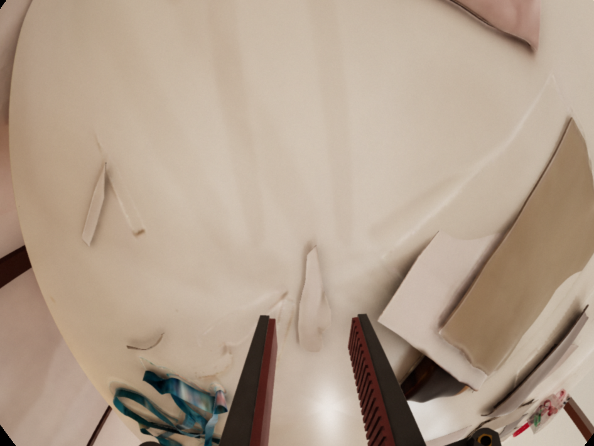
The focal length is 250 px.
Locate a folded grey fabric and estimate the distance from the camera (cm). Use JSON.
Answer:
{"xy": [512, 406], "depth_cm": 19.8}

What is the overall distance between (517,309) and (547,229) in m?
0.070

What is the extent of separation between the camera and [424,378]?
0.497ft

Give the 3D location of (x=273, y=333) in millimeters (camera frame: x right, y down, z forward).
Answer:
(-11, 50, 105)

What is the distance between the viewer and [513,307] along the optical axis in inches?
5.62

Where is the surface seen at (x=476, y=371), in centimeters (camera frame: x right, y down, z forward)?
(15.2, 12.8, 14.9)

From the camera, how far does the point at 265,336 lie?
0.103 metres

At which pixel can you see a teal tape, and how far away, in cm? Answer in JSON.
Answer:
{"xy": [178, 395], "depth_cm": 16.3}

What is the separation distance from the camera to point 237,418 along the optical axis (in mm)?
62

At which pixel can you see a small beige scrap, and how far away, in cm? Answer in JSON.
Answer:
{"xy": [100, 188], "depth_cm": 12.0}

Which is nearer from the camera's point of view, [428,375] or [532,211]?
[532,211]

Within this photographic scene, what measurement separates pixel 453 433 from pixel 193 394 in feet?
1.216

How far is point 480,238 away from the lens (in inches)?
5.23

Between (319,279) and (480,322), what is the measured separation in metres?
0.125

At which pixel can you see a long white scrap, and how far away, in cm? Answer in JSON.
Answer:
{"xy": [307, 329], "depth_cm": 14.9}

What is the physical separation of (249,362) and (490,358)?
7.89 inches

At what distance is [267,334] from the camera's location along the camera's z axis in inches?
4.11

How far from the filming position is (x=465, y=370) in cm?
14.6

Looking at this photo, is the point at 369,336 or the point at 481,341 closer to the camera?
the point at 369,336

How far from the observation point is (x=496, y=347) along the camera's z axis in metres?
0.145

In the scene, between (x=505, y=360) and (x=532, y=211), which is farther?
(x=505, y=360)

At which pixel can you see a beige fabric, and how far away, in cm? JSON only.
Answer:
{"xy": [561, 244], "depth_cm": 13.2}
